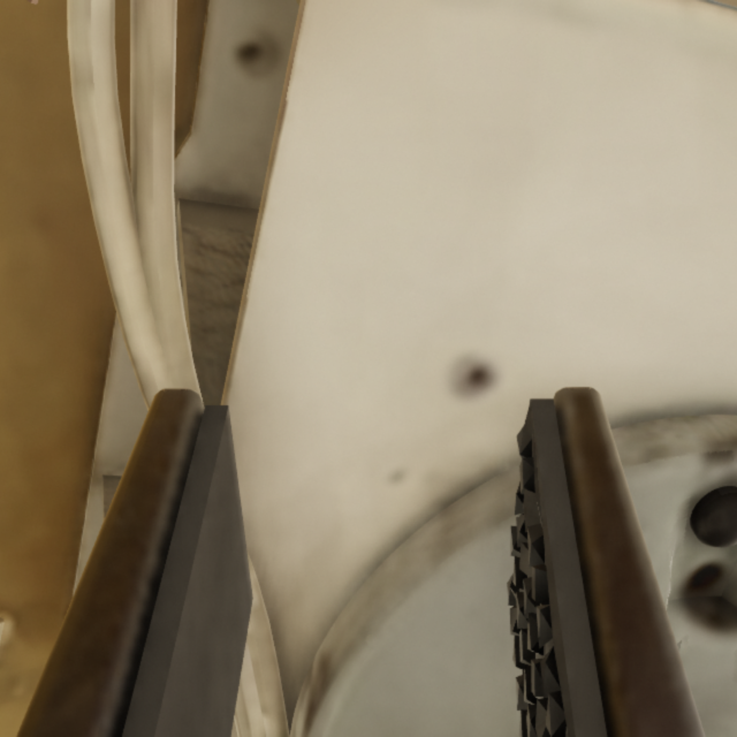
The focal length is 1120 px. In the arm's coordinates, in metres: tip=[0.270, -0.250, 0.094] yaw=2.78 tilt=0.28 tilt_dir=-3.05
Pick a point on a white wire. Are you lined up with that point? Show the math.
White wire: pixel (124, 225)
Going straight down, the gripper lands at: (309, 314)
Gap right in the image ≈ -0.021 m
Gap up in the image ≈ 0.016 m
Image right, in the arm's axes = (cos(yaw), sin(yaw)) = (cos(2.78), sin(2.78)) = (-0.935, 0.354)
Image up, in the arm's axes = (-sin(yaw), cos(yaw)) = (-0.354, -0.935)
Move = gap right * image right + gap up * image up = -0.021 * (-0.935, 0.354) + 0.016 * (-0.354, -0.935) = (0.014, -0.022) m
Target = tip + move = (0.270, -0.250) + (0.014, -0.022) = (0.284, -0.272) m
Length of the move = sqrt(0.014^2 + (-0.022)^2) = 0.026 m
Lined up (within 0.02 m)? 0.026 >= 0.02, so no
